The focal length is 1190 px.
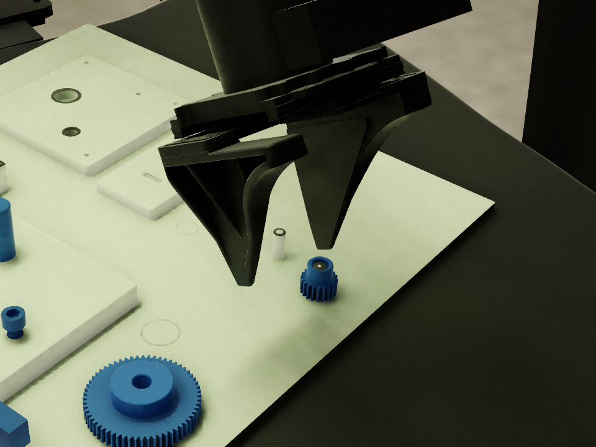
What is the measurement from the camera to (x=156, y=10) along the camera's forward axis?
1018mm

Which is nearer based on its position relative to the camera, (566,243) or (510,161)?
(566,243)

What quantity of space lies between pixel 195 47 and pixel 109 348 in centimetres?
36.9

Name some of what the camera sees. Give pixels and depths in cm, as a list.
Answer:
- blue peg (2, 228): 69.4 cm
- blue gear wheel (143, 388): 63.5 cm
- small blue block (6, 420): 58.9 cm
- small blue fastener (12, 321): 64.5 cm

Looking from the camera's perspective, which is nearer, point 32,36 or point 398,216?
point 398,216

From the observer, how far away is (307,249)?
75.5 centimetres

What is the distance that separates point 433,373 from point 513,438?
62 millimetres

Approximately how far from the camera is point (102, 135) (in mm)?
832

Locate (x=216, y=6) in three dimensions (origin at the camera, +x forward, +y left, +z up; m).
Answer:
(0.569, 0.039, 0.103)

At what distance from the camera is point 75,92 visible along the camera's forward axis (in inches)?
34.52

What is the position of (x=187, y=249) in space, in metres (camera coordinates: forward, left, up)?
(0.748, 0.069, -0.017)

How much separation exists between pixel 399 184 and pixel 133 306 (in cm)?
21.7

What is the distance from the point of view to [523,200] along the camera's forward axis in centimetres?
82.2

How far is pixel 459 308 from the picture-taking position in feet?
2.39

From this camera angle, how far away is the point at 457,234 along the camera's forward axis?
30.54 inches

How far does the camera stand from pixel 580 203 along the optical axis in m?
0.82

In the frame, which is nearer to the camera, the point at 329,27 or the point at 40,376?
the point at 329,27

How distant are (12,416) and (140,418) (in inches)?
2.59
